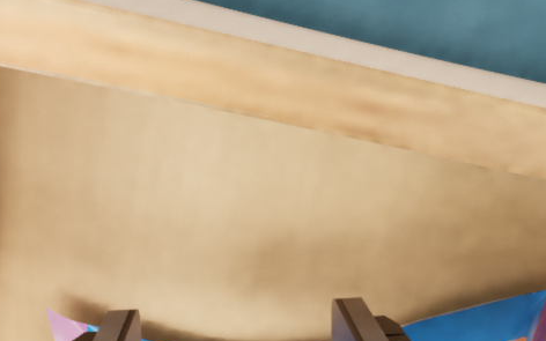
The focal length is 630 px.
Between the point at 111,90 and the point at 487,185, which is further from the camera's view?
the point at 487,185

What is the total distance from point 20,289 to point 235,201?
0.254 ft

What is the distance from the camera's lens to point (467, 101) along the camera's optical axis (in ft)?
0.299

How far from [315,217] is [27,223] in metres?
0.092

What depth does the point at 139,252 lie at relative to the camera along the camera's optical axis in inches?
8.15

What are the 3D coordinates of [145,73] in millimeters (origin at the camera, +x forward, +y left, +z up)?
(86, 17, 13)

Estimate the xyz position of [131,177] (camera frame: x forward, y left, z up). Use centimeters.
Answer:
(19.7, 4.4, -0.2)

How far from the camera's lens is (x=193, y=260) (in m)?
0.210

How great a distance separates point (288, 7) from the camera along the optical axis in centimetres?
18.4

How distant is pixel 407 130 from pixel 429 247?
0.131m

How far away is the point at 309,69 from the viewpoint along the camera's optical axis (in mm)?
88

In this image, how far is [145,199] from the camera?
200 millimetres

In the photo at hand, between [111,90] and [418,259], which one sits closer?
[111,90]

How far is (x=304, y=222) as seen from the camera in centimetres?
20.7

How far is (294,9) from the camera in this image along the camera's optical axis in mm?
184

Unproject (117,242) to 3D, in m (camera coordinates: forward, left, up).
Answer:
(0.205, 0.050, -0.023)

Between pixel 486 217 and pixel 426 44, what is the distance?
6.3 cm

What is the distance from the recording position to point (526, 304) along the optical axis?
211 mm

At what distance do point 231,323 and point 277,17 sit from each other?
0.344 feet

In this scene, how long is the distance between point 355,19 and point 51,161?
0.101 meters
